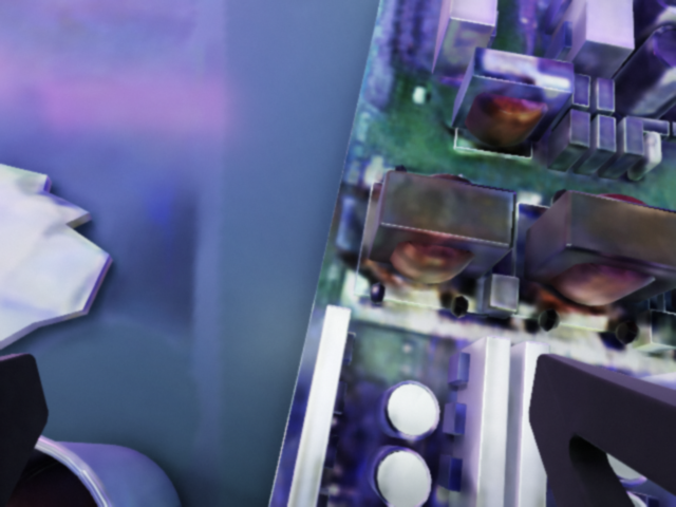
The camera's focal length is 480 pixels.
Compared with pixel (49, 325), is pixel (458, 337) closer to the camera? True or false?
True
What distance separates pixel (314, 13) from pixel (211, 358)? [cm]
Close to 20.1cm.
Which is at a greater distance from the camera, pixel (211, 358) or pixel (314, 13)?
My answer is pixel (314, 13).
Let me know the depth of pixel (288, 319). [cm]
I'd say 21.3cm.
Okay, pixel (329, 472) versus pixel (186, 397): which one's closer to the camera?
Pixel (329, 472) is closest.
